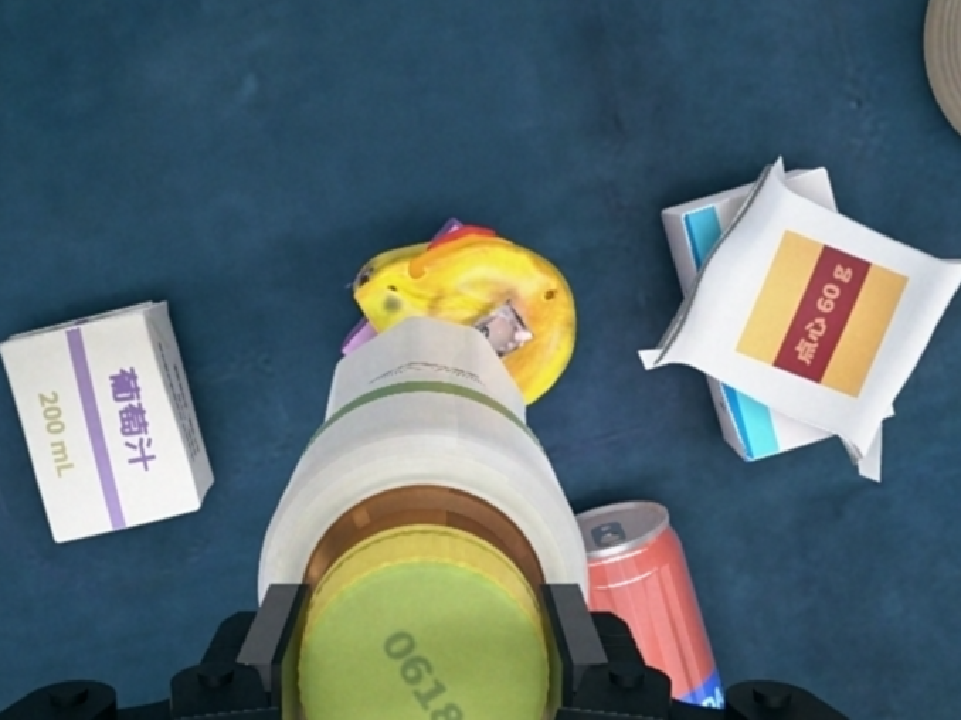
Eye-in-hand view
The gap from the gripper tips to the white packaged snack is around 30.2 cm.
